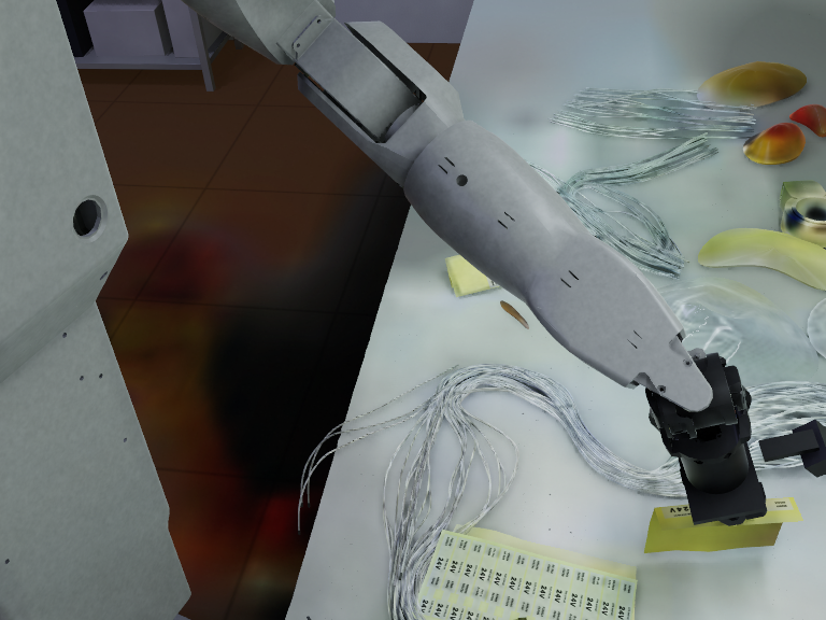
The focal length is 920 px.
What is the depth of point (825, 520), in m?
1.054
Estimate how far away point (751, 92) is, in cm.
181.0
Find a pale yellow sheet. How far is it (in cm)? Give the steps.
Position in the image: (541, 549)
Opposite edges: (470, 530), (635, 573)
Apparent size = √((635 - 470)² + (573 - 530)²) = 171 px
Physical size ≈ 18.9 cm
Distance from the camera = focal length · physical size / apparent size = 920 · 18.9 / 171 = 101.7 cm
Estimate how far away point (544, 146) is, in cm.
173.8
